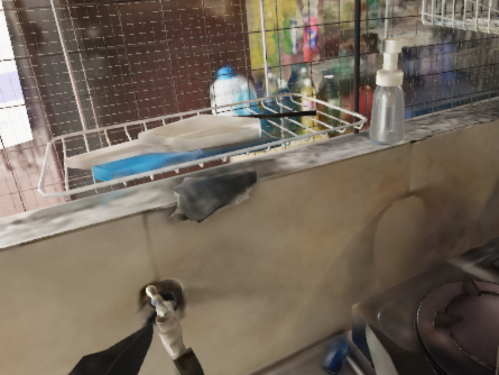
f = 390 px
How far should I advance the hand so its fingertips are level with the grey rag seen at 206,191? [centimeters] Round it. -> 32 cm
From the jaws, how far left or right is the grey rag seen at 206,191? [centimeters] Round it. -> left: 8 cm
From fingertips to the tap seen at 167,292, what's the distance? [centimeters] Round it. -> 39 cm
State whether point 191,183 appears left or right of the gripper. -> left
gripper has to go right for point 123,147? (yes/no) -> no
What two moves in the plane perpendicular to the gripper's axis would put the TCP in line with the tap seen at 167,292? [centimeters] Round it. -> left: 14 cm, down: 14 cm
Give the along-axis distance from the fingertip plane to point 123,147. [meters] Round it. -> 0.27 m
